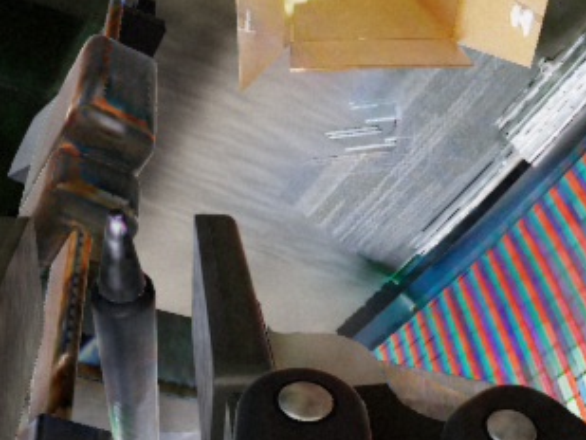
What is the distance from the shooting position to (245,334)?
0.06 m

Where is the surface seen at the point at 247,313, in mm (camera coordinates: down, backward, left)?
(10, -66, 5)

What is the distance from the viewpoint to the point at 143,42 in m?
0.72

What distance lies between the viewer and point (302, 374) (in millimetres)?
54

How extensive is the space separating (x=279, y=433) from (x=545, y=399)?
0.086ft

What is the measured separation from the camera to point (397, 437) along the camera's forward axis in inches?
2.16

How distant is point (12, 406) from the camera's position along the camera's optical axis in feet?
0.23

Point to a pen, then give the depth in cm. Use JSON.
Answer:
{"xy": [116, 291], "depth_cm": 8.7}

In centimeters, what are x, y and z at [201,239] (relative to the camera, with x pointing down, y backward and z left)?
(0.3, -8.0, 1.2)

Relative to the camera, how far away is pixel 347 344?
67mm

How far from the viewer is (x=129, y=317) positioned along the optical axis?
9.0cm

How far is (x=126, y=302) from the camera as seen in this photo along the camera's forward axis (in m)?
0.09
